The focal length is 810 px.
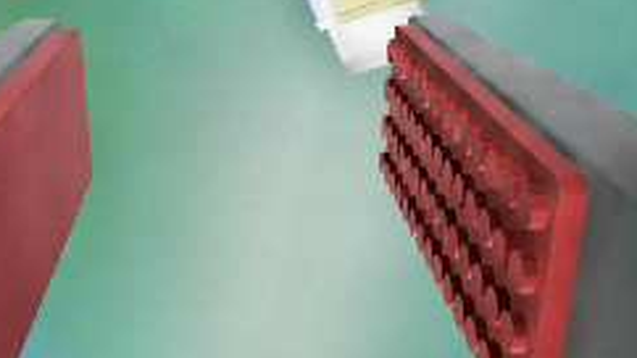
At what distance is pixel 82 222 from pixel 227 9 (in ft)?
0.230

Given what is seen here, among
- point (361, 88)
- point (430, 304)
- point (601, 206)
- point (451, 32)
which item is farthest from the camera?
point (430, 304)

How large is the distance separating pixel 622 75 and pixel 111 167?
0.377 feet

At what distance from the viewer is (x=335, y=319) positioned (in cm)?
21.4

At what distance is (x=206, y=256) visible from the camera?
20.6cm

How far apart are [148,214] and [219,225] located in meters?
0.018

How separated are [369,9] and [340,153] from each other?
0.155 ft

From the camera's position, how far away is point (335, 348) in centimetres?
21.9

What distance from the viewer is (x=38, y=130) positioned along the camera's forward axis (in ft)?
0.255

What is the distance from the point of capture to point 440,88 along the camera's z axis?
83 mm

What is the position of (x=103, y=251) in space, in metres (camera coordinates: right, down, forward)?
(-0.056, 0.019, 0.207)

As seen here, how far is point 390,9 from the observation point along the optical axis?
15.0 centimetres

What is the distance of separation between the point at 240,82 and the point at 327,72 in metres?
0.019

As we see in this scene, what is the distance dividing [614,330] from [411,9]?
10.5 cm

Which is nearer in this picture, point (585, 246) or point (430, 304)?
point (585, 246)

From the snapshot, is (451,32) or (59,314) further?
(59,314)

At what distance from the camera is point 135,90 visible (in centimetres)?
18.2

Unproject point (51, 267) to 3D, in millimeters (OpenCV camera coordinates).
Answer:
(-28, 9, 83)

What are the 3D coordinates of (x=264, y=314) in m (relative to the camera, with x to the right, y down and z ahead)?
(-0.015, 0.036, 0.215)

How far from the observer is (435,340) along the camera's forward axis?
8.48 inches

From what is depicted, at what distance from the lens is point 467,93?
76 millimetres

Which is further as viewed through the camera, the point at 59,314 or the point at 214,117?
the point at 59,314

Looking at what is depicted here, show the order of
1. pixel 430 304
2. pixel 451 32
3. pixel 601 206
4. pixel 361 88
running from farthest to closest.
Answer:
pixel 430 304
pixel 361 88
pixel 451 32
pixel 601 206
